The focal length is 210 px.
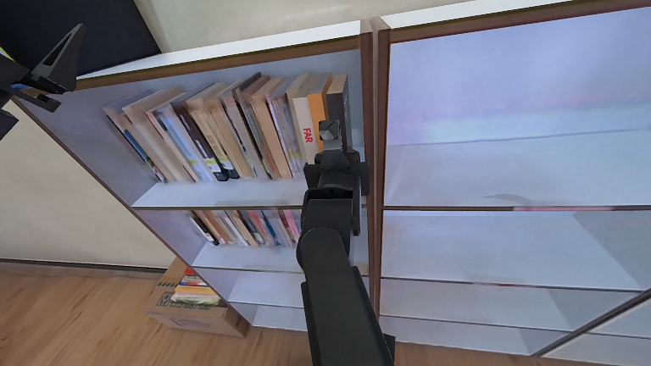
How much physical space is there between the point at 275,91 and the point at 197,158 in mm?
272

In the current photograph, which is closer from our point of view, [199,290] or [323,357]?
[323,357]

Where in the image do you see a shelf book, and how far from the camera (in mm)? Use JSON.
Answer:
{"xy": [266, 241], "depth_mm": 737}

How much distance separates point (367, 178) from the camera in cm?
33.2

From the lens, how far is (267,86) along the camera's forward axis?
45.7 cm

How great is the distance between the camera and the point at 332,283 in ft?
0.61

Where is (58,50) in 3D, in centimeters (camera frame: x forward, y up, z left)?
(24.1, 14.9, 30.0)

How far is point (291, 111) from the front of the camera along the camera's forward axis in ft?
1.42

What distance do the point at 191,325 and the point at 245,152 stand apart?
1.08 m

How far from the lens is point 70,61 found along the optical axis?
0.750 ft

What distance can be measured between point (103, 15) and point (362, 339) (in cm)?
66.4

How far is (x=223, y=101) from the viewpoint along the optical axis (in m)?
0.44

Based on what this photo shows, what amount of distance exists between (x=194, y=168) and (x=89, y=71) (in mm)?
257

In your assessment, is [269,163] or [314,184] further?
[269,163]

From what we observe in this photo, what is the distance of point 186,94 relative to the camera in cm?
47.6

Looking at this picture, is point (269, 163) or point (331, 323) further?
point (269, 163)

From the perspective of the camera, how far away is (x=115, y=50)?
421mm

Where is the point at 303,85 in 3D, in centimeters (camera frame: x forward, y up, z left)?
(41.9, 19.2, 4.2)

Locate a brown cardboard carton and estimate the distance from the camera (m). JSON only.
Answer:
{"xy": [221, 314], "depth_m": 0.942}
